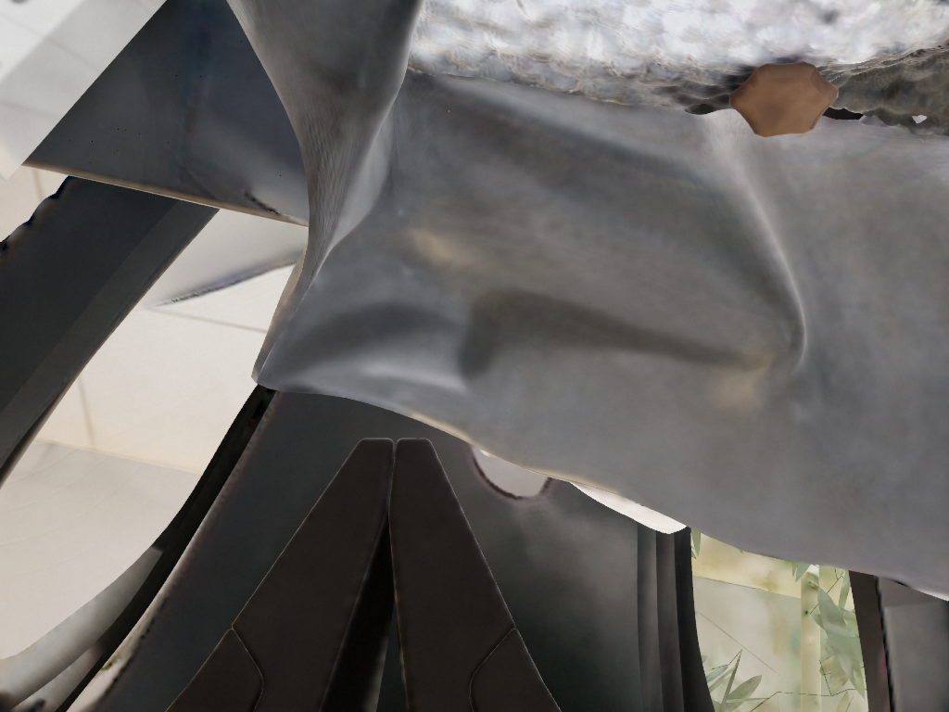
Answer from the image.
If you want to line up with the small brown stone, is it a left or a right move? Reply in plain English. right
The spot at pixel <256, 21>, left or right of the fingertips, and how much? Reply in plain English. Around 31 mm to the left.
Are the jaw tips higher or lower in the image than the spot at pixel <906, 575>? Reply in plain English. In the image, the jaw tips appear higher than the spot at pixel <906, 575>.
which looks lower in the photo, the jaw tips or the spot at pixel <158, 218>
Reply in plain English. The jaw tips are lower in the photo.
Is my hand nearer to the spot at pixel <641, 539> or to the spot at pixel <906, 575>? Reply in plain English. The spot at pixel <906, 575> — that one's closer.
